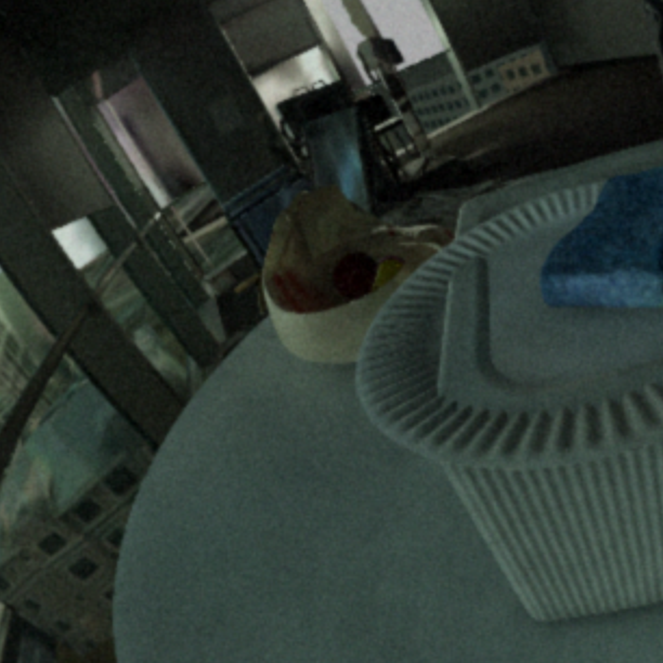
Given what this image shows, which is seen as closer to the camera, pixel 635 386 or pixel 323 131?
pixel 635 386

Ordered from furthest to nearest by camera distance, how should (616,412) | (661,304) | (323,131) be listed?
(323,131) > (661,304) > (616,412)

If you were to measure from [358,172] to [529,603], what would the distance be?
1.354 meters

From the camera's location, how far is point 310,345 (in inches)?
22.12

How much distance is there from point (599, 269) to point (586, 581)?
15.7 centimetres

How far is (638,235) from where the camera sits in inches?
7.65

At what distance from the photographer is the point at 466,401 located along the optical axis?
19.2 centimetres

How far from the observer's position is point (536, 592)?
0.720 feet

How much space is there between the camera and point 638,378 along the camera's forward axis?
0.149 metres

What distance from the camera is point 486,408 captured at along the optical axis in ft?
0.598

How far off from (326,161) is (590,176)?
1.519 meters

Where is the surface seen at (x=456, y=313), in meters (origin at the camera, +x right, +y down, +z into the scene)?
(0.064, -0.010, 0.251)

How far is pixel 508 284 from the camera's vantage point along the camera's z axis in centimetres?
25.3

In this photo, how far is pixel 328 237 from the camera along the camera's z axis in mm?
743

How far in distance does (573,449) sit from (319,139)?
1744mm

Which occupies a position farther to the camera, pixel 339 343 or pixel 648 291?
pixel 339 343

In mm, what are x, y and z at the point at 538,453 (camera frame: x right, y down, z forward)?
(65, 39, 144)
